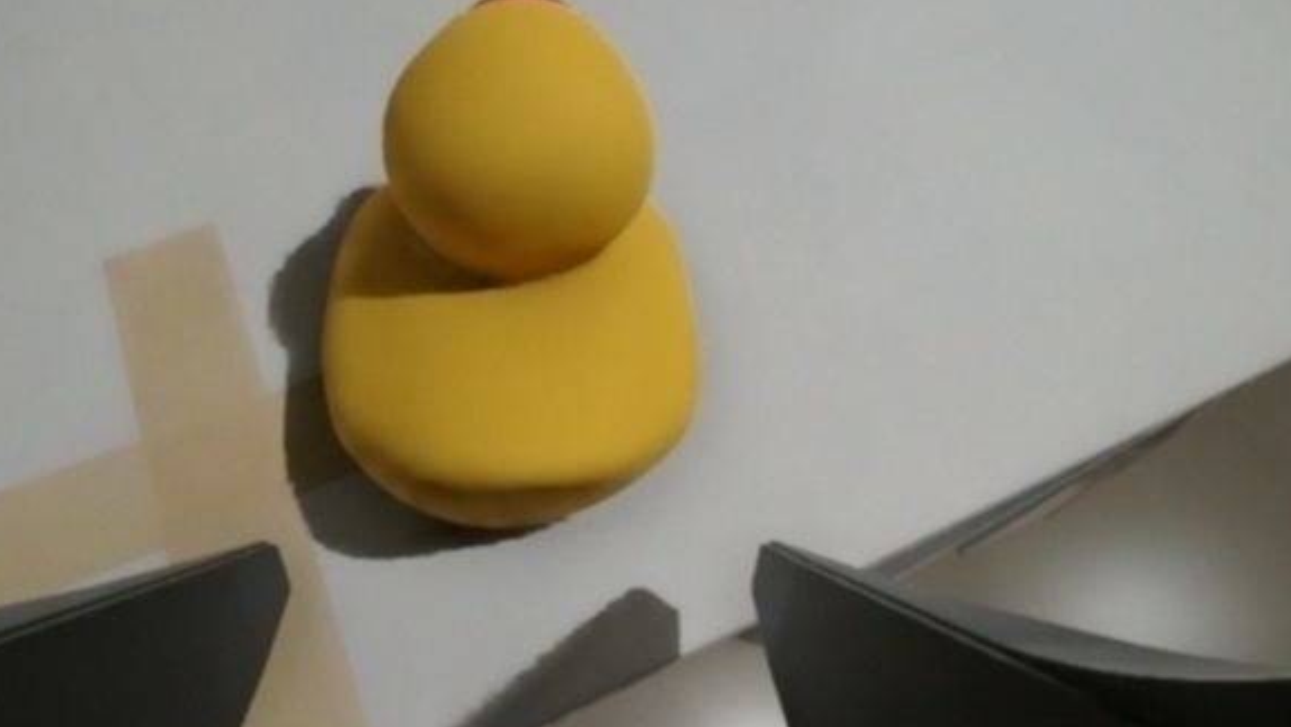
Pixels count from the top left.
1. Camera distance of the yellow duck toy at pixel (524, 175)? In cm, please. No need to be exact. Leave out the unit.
11
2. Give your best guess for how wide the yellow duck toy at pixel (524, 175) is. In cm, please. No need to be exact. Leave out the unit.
7
